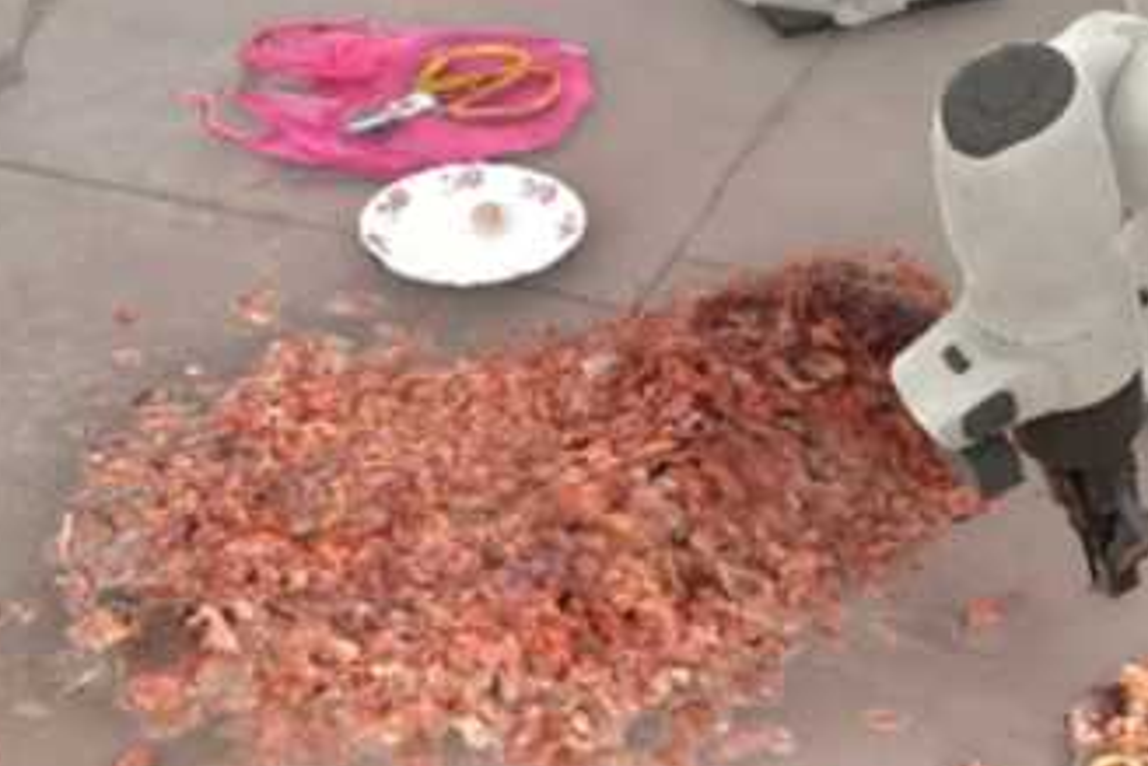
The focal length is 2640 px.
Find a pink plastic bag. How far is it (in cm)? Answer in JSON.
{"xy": [390, 68], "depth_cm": 203.0}
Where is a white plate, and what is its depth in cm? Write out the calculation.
Position in the image: (432, 243)
Edge pixels: (361, 223), (584, 223)
Apparent size = 584 - 361 = 223 px
True size: about 15.4 cm
Distance from the camera = focal length * true size / apparent size = 2640 * 15.4 / 223 = 182.3 cm
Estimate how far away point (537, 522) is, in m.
1.563
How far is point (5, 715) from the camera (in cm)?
143.6
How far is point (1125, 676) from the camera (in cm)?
149.7
